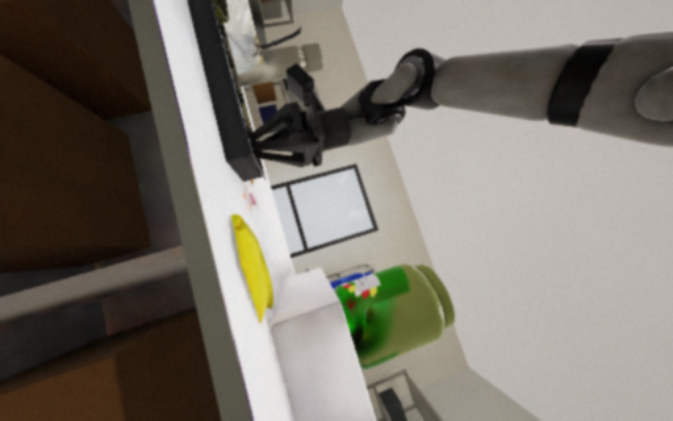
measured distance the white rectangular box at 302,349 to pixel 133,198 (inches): 27.2
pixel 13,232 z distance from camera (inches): 14.2
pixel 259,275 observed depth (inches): 9.5
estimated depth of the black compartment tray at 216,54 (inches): 12.4
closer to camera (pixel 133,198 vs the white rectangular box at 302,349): white rectangular box at 302,349
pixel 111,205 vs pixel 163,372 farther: pixel 111,205
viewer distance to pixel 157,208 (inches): 28.6
